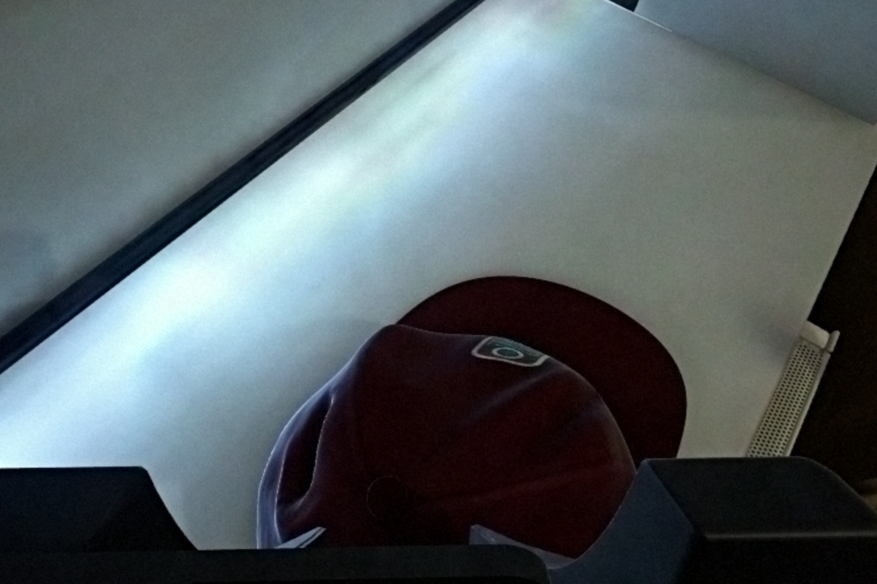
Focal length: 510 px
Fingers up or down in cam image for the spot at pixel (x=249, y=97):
Up
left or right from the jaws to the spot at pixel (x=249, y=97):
Left
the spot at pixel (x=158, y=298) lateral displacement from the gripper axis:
Left by 16.8 cm
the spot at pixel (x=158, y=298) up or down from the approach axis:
Down
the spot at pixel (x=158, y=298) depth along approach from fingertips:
22.1 cm
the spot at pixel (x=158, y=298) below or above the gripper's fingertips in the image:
Above
